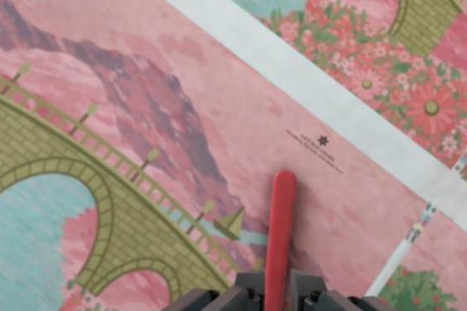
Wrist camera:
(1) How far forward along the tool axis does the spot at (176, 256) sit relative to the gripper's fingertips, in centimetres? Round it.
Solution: 3 cm.
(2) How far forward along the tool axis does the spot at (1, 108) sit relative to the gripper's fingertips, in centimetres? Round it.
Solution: 3 cm.
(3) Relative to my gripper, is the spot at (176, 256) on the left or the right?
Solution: Left.
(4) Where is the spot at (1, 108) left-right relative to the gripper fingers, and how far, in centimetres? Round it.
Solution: Left: 16 cm.
